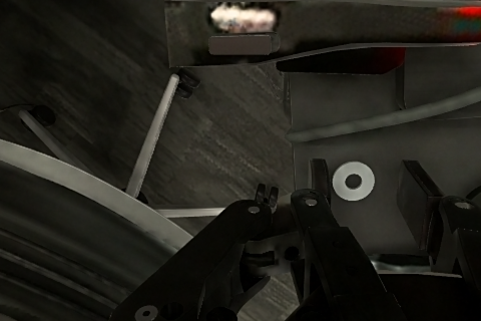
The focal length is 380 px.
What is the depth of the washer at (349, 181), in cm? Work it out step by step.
Actual span: about 1.9 cm
Edges: (332, 181), (374, 181)
Span in the image = 374 - 332 = 42 px
Distance = focal length * actual span / span in the image = 380 * 1.9 / 42 = 17.2 cm
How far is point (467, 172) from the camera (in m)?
0.176
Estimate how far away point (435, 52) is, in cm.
14.6
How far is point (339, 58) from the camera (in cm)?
14.9
